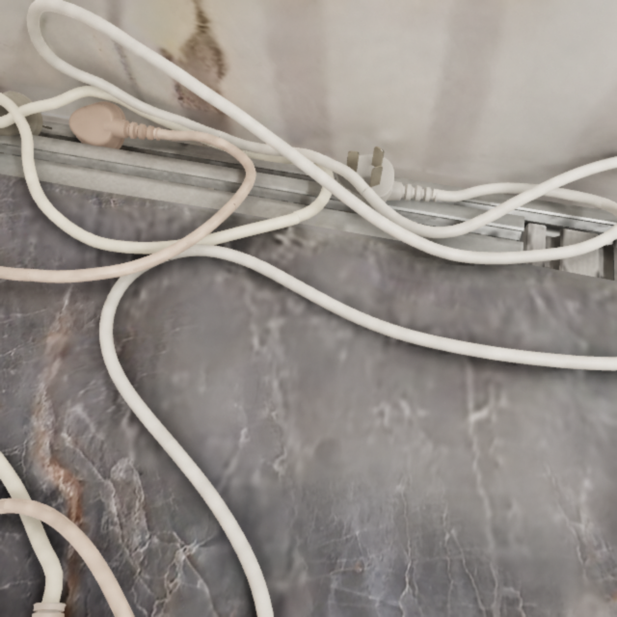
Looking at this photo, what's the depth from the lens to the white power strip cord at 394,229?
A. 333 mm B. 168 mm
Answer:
A.
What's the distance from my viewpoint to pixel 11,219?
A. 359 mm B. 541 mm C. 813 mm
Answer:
A.
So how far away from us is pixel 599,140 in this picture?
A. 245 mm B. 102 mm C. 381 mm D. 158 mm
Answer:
C.
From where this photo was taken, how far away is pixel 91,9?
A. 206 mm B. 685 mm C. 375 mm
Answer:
C.
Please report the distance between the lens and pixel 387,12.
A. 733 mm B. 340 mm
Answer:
B.
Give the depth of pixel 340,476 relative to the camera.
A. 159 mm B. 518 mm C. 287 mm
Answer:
C.
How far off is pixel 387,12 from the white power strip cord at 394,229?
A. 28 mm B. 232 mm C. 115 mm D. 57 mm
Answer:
C.
